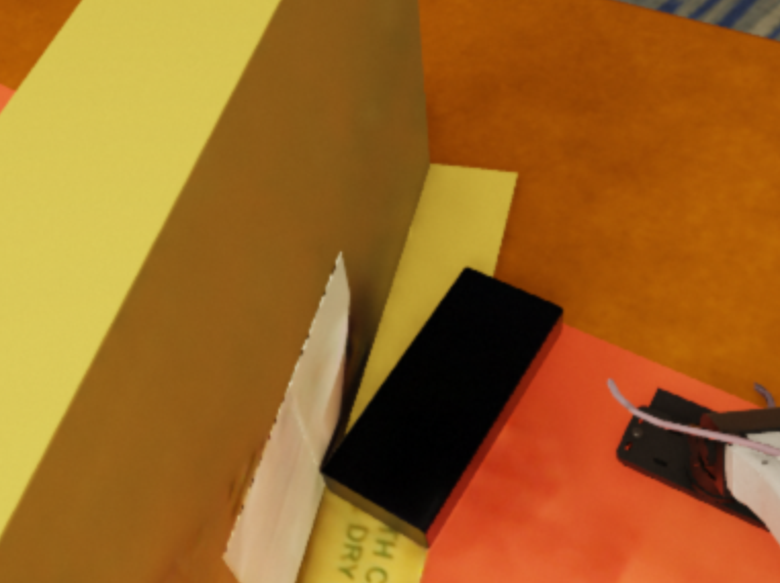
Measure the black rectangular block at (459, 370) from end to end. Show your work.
Actual size ~ 30.3 cm
Edges: (372, 515), (511, 286)
Size in pixels = sqrt((511 - 372)**2 + (515 - 286)**2) = 268 px
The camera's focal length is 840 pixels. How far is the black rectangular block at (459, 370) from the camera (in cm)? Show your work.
Distance from the camera = focal length * actual size / size in pixels = 840 * 30.3 / 268 = 95.0 cm
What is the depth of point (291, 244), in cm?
67.1
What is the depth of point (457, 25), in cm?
135.1
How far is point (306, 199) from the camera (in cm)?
68.6
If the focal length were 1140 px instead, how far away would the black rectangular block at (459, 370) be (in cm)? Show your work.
Distance from the camera = focal length * actual size / size in pixels = 1140 * 30.3 / 268 = 128.9 cm
